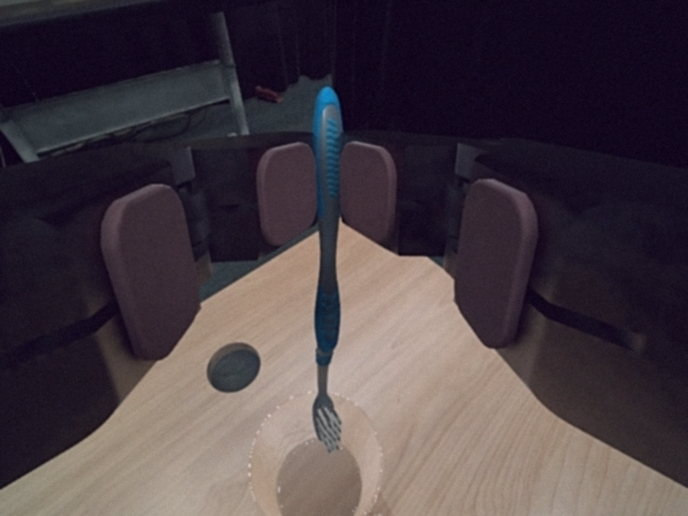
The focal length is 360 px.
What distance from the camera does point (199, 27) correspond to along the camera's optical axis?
166.9 cm

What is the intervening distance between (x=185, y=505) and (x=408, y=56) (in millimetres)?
1567

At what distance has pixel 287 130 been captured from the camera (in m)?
1.81

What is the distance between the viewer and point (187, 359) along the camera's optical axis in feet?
1.12

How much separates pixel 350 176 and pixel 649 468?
1.204 feet

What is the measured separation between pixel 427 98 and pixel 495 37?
1.212 ft

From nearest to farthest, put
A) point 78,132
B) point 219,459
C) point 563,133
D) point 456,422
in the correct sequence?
1. point 219,459
2. point 456,422
3. point 563,133
4. point 78,132

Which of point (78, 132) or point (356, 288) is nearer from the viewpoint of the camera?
point (356, 288)

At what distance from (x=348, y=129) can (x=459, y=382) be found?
1.30m

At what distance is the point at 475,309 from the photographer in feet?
0.23

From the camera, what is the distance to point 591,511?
27.6cm

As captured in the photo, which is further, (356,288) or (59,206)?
(356,288)

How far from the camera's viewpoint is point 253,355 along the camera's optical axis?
0.37m

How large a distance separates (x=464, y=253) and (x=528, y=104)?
53.04 inches

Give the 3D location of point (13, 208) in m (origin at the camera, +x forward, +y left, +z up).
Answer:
(0.042, 0.039, 0.006)

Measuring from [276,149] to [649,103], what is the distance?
1230 mm

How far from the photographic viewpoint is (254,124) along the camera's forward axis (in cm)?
183.5

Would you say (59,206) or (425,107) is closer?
(59,206)

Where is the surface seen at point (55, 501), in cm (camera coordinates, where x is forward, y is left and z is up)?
(26.8, 21.7, -18.2)

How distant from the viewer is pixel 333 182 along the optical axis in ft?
0.45

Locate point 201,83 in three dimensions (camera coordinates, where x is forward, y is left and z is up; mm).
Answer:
(1431, 573, 698)

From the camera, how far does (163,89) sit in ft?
4.42

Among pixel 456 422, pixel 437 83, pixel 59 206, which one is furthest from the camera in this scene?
pixel 437 83
